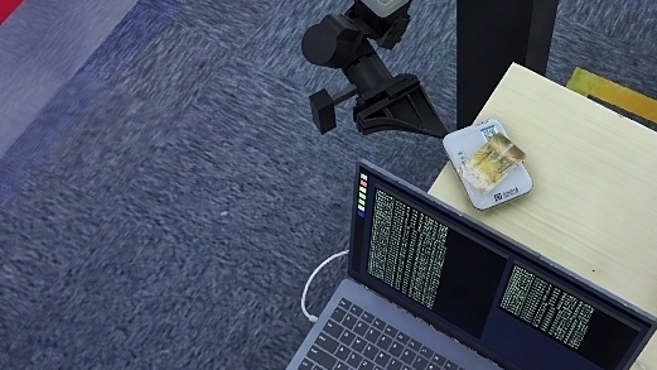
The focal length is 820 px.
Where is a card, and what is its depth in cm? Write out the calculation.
Position in the image: (483, 162)
Endpoints: (470, 183), (513, 143)
Size in pixels = √((513 - 470)² + (183 - 143)²) = 59 px
Physical size ≈ 8.4 cm
Depth = focal length × physical size / size in pixels = 820 × 8.4 / 59 = 116.7 cm
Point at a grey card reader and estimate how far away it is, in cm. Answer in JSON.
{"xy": [506, 188], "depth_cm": 111.3}
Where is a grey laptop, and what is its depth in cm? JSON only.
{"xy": [478, 304], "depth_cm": 95.8}
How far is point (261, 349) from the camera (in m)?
1.78
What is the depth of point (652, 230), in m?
1.10
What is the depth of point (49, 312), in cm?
184.8
